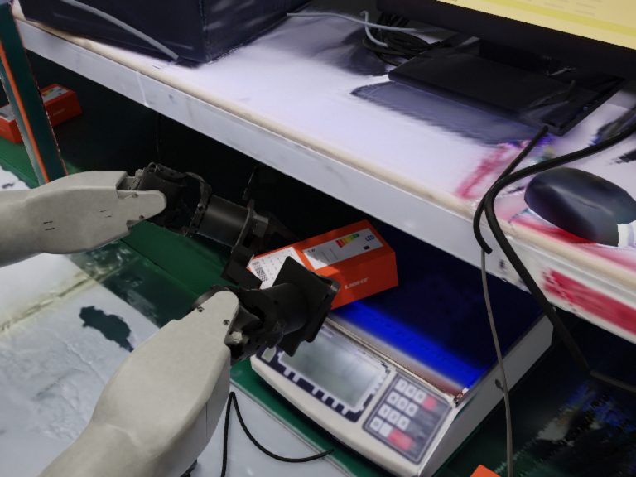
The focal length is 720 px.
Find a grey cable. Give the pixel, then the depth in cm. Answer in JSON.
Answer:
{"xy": [138, 35], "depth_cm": 93.5}

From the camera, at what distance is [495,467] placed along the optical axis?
0.937 meters

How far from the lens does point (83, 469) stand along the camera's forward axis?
589 mm

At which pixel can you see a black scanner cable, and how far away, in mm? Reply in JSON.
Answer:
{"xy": [238, 415], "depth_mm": 991}

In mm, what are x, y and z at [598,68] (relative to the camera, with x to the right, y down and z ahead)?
(282, -171, 727)

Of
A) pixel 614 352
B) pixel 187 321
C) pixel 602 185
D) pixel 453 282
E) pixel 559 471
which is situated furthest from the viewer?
pixel 614 352

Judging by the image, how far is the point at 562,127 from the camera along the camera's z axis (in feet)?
2.354

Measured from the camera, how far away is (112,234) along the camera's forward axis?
3.085 feet

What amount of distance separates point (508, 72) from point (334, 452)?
51.4 cm

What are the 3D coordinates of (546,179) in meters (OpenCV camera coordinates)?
(0.196, -0.051, 0.621)

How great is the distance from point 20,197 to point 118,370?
1.279 feet

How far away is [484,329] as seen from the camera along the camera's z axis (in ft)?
3.068

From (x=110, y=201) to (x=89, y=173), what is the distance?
0.086m

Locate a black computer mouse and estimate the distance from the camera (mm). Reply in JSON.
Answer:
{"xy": [595, 221], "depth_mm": 585}

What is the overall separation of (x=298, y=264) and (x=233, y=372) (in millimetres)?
281

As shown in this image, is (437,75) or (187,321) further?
(437,75)

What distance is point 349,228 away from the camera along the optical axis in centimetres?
100.7

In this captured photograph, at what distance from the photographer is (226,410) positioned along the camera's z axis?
995 millimetres

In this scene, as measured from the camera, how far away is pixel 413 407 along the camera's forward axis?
0.878 meters

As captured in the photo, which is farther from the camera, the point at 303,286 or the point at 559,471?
the point at 559,471
